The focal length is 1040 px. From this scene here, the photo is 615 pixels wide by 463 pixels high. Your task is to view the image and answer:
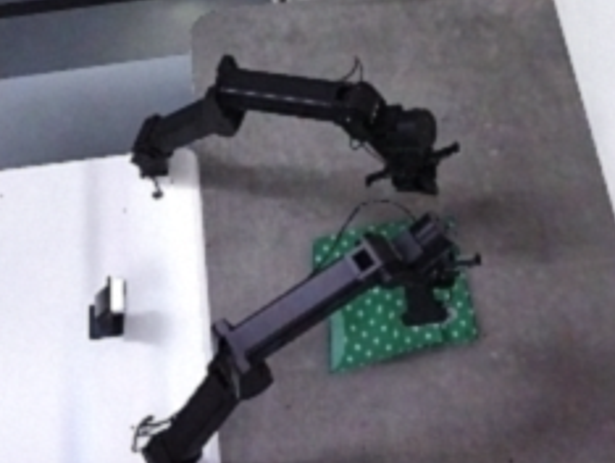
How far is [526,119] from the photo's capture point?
2.019 m

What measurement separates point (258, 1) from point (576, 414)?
180.3 centimetres

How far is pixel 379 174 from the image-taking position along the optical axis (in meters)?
1.719

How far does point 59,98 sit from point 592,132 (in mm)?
1654

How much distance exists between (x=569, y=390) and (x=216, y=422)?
61.9cm

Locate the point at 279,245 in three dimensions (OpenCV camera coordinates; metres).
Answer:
(-0.050, 0.026, 1.947)

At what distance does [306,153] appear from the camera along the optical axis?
202.7 cm

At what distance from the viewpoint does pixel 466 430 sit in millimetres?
1771

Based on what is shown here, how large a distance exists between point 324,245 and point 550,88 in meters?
0.565

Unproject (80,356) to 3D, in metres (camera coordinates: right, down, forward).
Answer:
(-0.400, 0.219, 1.878)

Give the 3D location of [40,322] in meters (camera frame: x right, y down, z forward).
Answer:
(-0.477, 0.161, 1.911)

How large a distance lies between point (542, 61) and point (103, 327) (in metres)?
1.002

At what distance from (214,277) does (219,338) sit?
0.487 m

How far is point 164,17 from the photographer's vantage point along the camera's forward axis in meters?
3.132

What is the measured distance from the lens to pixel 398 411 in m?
1.795

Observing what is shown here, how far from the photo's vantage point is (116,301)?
1.796 metres

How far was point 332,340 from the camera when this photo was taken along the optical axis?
6.069 feet

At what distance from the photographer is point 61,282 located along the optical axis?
1.942 meters
